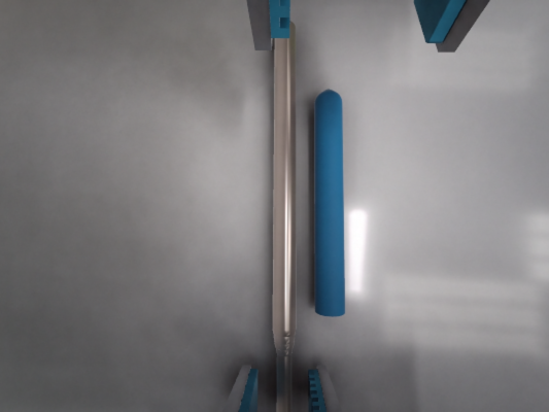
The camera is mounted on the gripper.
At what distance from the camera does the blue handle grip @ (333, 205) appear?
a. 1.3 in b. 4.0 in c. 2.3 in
b

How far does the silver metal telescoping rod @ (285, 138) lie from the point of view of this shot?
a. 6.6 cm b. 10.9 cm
b

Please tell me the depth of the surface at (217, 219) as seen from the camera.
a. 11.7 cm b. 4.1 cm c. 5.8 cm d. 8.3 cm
a

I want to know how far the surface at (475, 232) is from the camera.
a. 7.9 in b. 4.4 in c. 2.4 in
b

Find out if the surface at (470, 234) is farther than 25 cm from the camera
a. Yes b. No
b

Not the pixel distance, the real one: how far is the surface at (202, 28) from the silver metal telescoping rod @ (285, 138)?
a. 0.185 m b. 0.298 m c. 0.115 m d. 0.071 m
d

